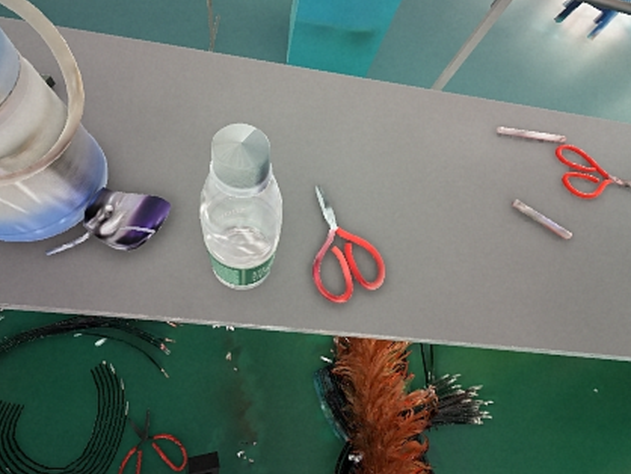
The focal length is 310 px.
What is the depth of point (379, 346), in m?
0.645
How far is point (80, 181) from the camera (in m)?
0.289
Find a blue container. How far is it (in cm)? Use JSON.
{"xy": [49, 172], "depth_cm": 25.3}
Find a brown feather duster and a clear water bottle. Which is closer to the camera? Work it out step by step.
Brown feather duster: pixel (373, 357), depth ≈ 64.1 cm
Clear water bottle: pixel (249, 248), depth ≈ 20.9 cm
Comparison: 20.9 < 64.1
Closer: clear water bottle
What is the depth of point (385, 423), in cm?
59.2
